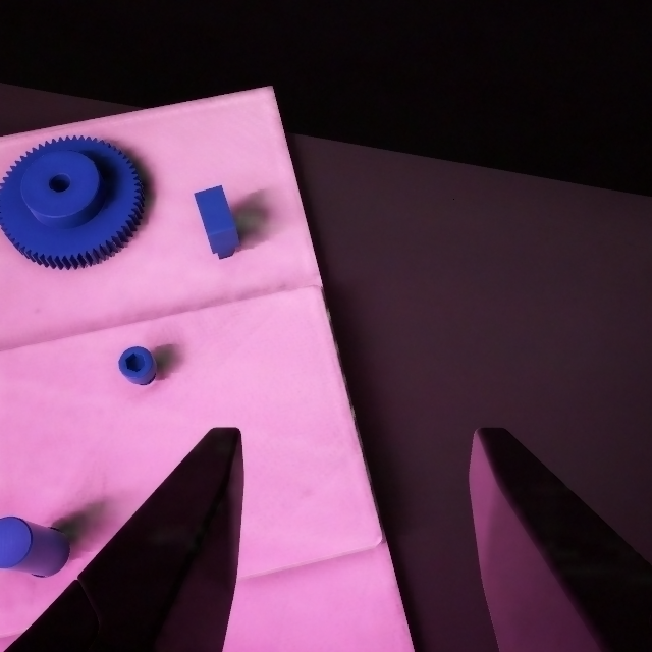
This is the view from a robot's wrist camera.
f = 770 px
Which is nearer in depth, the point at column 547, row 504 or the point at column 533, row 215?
The point at column 547, row 504
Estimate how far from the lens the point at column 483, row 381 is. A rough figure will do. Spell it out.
Thirty-two centimetres
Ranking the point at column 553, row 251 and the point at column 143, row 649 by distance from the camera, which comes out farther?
The point at column 553, row 251
